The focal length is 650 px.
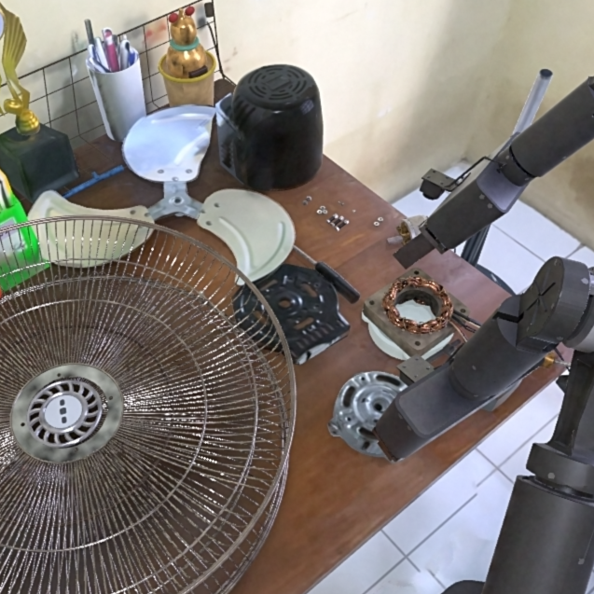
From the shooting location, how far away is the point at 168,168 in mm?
1010

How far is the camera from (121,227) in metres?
0.930

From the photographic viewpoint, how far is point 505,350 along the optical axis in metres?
0.479

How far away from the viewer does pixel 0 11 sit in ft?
2.728

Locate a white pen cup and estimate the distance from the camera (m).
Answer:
(117, 117), 1.041 m

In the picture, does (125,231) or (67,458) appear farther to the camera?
(125,231)

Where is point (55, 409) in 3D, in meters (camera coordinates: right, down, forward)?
(-0.261, 0.122, 0.683)

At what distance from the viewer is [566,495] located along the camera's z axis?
0.427 metres

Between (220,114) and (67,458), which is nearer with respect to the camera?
(67,458)

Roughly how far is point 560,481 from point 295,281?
0.520 meters

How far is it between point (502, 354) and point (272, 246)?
473mm

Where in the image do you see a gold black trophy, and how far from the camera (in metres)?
(20, 158), 0.942 metres

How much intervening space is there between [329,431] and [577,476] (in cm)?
37.5

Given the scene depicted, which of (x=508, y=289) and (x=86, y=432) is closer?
(x=86, y=432)

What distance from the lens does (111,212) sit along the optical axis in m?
0.943

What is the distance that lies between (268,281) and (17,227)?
1.075 ft

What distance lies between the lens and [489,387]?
52.8 centimetres

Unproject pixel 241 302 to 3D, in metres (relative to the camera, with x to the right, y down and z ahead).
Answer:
(-0.074, 0.008, 0.870)

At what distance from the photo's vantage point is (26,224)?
2.558 ft
